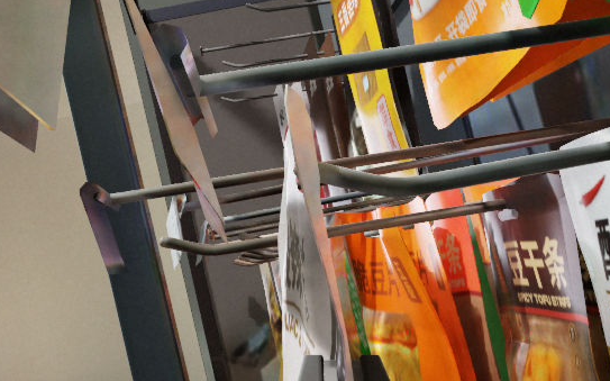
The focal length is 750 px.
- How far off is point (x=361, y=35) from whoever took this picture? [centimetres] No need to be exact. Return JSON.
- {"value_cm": 73}
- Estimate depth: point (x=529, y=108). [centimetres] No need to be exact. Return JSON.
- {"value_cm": 80}
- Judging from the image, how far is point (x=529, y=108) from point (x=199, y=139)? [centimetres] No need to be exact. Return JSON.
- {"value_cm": 100}
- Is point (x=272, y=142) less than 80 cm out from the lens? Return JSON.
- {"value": false}
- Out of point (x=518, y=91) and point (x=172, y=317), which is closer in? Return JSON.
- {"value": "point (x=172, y=317)"}
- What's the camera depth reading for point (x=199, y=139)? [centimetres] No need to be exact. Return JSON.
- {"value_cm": 168}
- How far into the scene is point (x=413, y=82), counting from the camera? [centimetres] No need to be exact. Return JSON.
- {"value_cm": 117}
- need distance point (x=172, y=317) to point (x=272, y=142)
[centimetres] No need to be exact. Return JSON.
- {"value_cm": 127}
